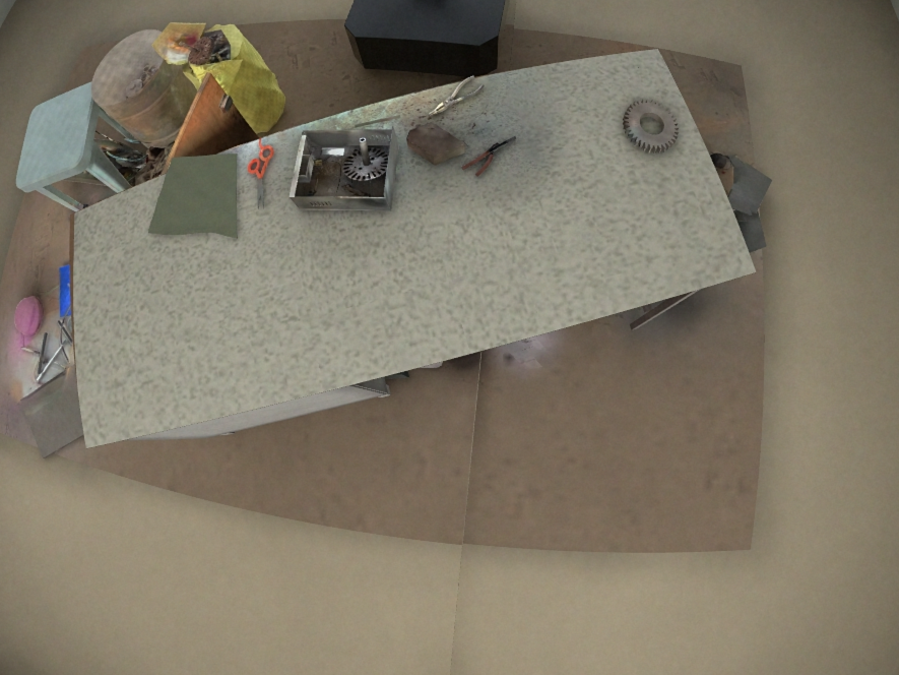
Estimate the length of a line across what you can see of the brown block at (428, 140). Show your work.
Real span ≈ 11.4 cm
Endpoints: (411, 129), (454, 157)
Span in pixels = √((454 - 411)² + (157 - 129)²) = 51 px
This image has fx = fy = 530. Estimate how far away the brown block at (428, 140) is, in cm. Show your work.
Distance from the camera = focal length × real span / span in pixels = 530 × 11.4 / 51 = 118.5 cm
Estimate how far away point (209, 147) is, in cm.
133.6
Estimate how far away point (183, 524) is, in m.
1.660
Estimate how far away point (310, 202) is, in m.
1.065
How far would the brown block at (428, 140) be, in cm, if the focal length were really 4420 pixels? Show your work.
Distance from the camera = focal length × real span / span in pixels = 4420 × 11.4 / 51 = 988.0 cm
